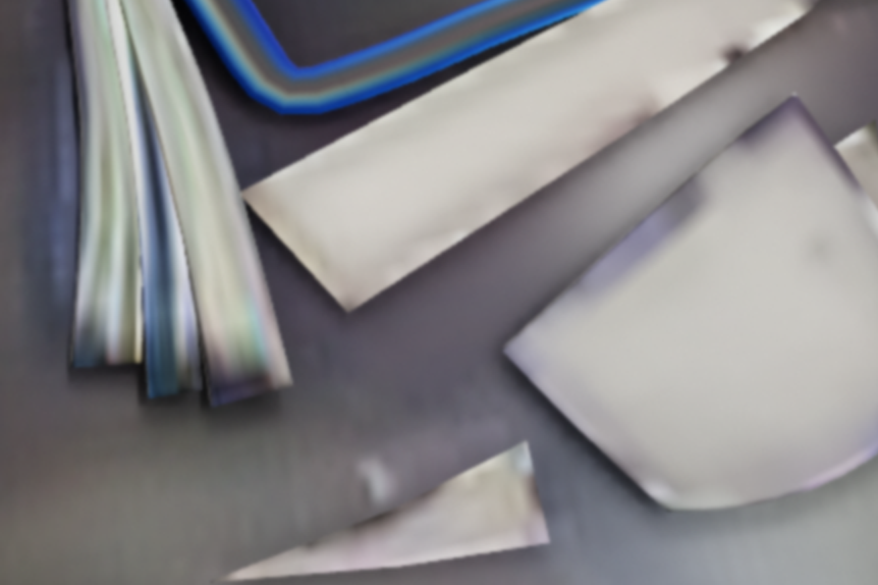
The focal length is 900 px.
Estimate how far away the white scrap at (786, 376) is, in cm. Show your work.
True size: about 6.5 cm
Endpoints: (644, 216), (863, 463)
Size in the image = sqrt((863 - 644)^2 + (463 - 216)^2) = 330 px
Distance = focal length * true size / size in the image = 900 * 6.5 / 330 = 17.7 cm
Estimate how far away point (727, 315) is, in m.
0.184
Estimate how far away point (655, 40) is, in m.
0.216
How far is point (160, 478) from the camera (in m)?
0.172
